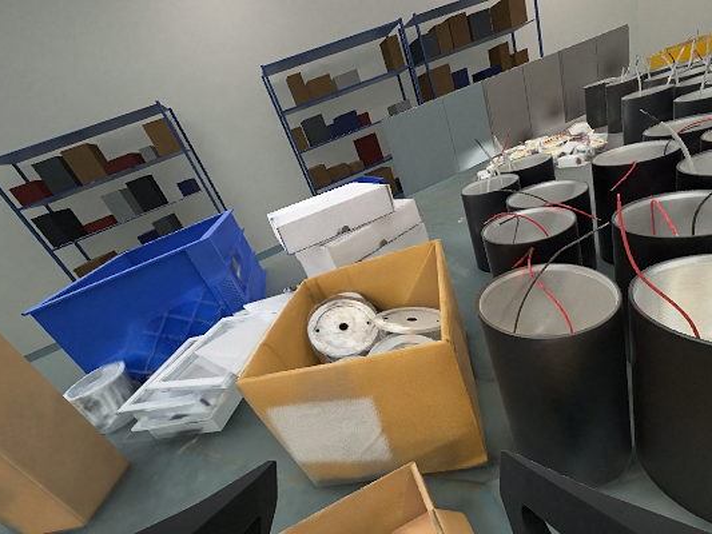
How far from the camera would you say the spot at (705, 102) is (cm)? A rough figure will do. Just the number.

52

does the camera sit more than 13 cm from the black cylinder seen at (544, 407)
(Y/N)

Y

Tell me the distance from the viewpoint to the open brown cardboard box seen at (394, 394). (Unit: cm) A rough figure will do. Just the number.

26

